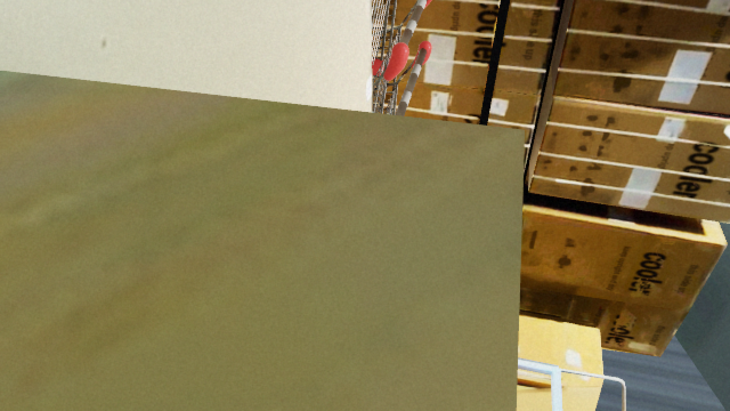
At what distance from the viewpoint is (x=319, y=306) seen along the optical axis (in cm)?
13.0

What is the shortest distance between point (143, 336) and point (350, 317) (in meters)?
0.049

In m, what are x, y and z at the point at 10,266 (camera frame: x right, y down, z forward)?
(-0.094, 0.016, 0.141)

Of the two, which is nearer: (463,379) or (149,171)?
(463,379)

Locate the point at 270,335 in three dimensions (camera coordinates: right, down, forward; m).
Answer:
(-0.022, 0.030, 0.124)

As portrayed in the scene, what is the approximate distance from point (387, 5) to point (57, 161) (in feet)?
4.931

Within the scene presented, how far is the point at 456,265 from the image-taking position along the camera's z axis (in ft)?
0.452

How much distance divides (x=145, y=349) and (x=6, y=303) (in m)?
0.042

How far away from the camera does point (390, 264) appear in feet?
0.454

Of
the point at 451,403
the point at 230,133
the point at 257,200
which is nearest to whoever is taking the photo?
the point at 451,403

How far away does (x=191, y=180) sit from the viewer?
0.164 meters

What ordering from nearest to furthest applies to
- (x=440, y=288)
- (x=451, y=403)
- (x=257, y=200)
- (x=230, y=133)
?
(x=451, y=403) < (x=440, y=288) < (x=257, y=200) < (x=230, y=133)

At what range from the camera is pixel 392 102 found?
5.844ft

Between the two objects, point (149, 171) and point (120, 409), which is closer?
point (120, 409)

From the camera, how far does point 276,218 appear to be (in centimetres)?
15.1

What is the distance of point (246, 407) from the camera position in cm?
11.2

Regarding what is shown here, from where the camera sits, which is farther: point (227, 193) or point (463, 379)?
point (227, 193)

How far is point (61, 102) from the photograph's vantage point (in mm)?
197

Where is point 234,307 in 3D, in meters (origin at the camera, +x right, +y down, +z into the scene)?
(-0.032, 0.025, 0.130)

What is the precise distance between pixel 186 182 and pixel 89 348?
58mm

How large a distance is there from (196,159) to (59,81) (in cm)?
8.1

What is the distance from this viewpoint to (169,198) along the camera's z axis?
0.520ft

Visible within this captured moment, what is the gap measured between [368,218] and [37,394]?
89mm
